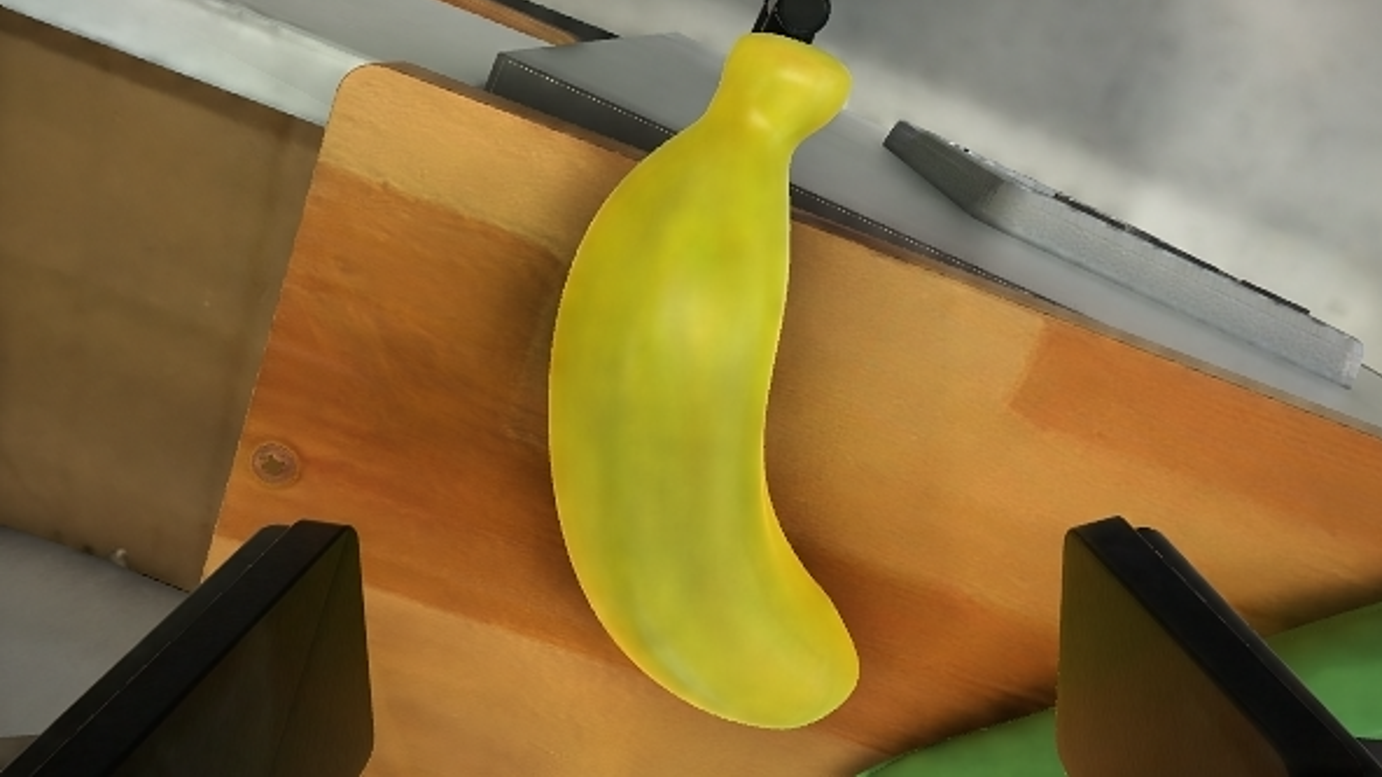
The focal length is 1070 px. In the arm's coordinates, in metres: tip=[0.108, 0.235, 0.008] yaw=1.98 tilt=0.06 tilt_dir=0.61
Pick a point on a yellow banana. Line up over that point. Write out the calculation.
Yellow banana: at (745, 614)
Spot straight below the gripper: (719, 453)
Gap right in the image ≈ 0.003 m
Gap up in the image ≈ -0.023 m
Image right, in the arm's axes = (cos(yaw), sin(yaw)) = (cos(1.98), sin(1.98)) = (-0.398, 0.917)
Image up, in the arm's axes = (-sin(yaw), cos(yaw)) = (-0.917, -0.398)
Move = gap right * image right + gap up * image up = 0.003 * (-0.398, 0.917) + (-0.023) * (-0.917, -0.398) = (0.020, 0.012) m
Goal = tip + move = (0.108, 0.235) + (0.020, 0.012) = (0.128, 0.247) m
Length of the move = sqrt(0.020^2 + 0.012^2) = 0.023 m
Already lined up (within 0.02 m)? 0.023 >= 0.02, so no
